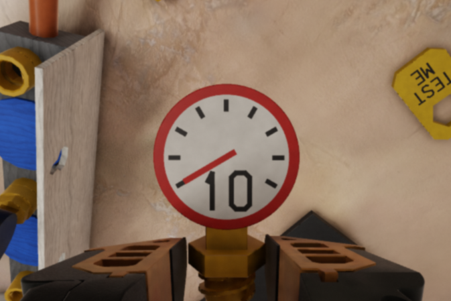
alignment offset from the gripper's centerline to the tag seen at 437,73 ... 180 millimetres right, 53 millimetres up
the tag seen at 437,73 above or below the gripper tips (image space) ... above
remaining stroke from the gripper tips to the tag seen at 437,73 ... 200 millimetres
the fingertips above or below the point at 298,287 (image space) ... above
